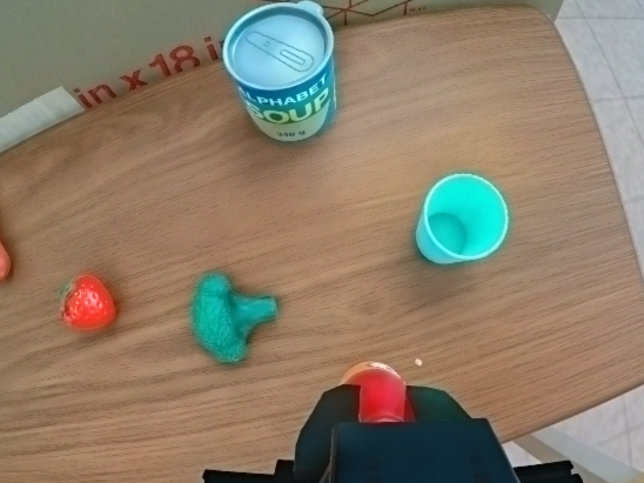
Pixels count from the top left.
| viewer distance to point x=478, y=267 (centimetres) | 28.8 |
| the red toy fruit seen at x=81, y=300 range from camera (centimetres) | 26.3 |
| nearest to cam (point x=404, y=427|the turquoise cup seen at x=470, y=233) | point x=404, y=427 |
| camera depth of the blue soup can seen at x=317, y=105 (centimetres) | 27.2 |
| farther-by point x=232, y=181 vs the green broccoli seen at x=222, y=317 (centimetres) | 4.3 |
| depth excess of point x=581, y=29 over point x=0, y=136 (centimetres) | 75.8 |
| point x=642, y=375 camera range (centimetres) | 26.4 |
